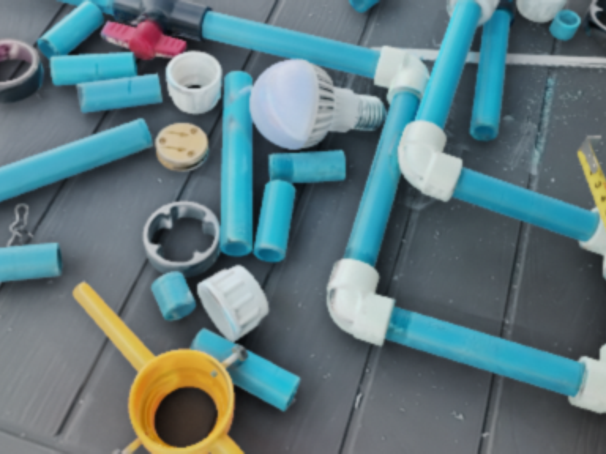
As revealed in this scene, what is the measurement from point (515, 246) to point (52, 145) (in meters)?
0.338

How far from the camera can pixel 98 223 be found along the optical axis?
48.7 centimetres

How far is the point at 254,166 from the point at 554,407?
25.9cm

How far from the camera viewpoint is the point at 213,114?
541mm

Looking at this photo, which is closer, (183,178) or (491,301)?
(491,301)

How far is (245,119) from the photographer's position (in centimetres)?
51.5

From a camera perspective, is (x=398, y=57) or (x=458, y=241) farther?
(x=398, y=57)

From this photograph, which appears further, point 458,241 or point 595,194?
point 458,241

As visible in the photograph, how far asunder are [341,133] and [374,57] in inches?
2.47

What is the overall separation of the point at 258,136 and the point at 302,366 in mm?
182

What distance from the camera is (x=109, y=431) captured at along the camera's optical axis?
16.41 inches

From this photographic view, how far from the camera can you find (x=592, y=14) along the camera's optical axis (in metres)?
0.601

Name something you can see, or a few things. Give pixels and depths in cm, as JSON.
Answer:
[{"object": "blue pipe assembly", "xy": [401, 152], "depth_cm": 48.2}, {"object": "white led bulb", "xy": [303, 104], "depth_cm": 47.9}, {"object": "white nut", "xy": [231, 301], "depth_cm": 42.2}]

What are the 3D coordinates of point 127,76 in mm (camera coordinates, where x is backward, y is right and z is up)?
(-538, -132, 113)

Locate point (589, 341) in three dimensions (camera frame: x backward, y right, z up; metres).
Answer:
(-0.466, 0.188, -0.075)

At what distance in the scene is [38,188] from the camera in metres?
0.497

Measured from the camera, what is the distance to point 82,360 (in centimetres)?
43.7

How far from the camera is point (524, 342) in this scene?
463 mm
